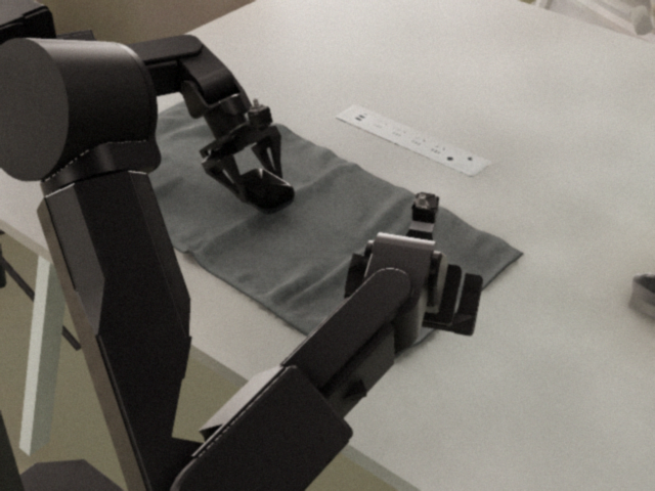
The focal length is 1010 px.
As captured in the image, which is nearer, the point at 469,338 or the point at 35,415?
the point at 469,338

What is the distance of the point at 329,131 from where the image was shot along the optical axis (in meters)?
1.755

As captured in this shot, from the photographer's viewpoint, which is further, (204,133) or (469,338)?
(204,133)

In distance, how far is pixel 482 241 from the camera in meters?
1.491

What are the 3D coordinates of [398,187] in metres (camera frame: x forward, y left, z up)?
(1.604, -0.113, 0.092)

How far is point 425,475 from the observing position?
1.156 meters

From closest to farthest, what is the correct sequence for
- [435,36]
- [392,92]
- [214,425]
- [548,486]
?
[214,425] → [548,486] → [392,92] → [435,36]

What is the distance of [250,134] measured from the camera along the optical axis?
4.951 feet

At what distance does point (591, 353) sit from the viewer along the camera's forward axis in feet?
4.305

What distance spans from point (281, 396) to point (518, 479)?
43.1 cm

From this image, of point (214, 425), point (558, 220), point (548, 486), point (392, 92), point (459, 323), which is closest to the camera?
point (214, 425)

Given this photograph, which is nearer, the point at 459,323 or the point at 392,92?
the point at 459,323

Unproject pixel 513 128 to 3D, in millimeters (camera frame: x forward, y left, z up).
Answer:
(1758, -324, 204)

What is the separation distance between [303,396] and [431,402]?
437 millimetres

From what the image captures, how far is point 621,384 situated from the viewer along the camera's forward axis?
126.8cm

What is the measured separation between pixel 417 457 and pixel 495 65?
3.253ft

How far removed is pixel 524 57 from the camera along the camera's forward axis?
1.966 meters

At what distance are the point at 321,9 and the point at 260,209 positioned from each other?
31.09 inches

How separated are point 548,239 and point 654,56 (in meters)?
0.660

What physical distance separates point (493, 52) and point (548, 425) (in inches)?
38.38

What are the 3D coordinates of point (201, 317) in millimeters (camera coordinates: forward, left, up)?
(1374, 172, -98)

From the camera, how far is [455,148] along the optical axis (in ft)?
5.587

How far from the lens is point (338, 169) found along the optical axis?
164.4 cm
